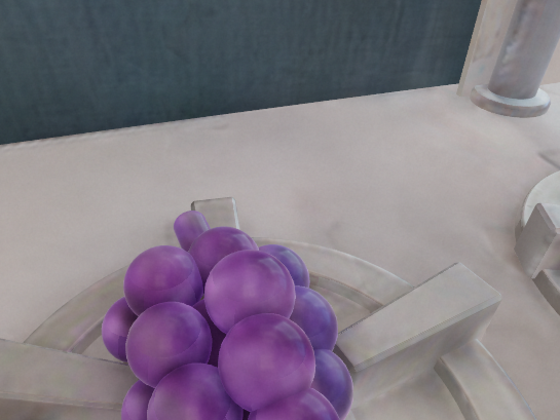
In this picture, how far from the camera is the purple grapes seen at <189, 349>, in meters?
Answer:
0.074
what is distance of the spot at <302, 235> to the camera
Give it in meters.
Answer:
0.159
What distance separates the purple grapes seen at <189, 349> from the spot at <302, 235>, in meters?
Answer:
0.089
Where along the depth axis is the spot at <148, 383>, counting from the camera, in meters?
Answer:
0.075
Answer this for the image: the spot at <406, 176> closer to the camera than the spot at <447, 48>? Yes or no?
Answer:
yes
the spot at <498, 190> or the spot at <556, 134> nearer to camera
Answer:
spot at <498, 190>
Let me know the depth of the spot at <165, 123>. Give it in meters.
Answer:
0.224
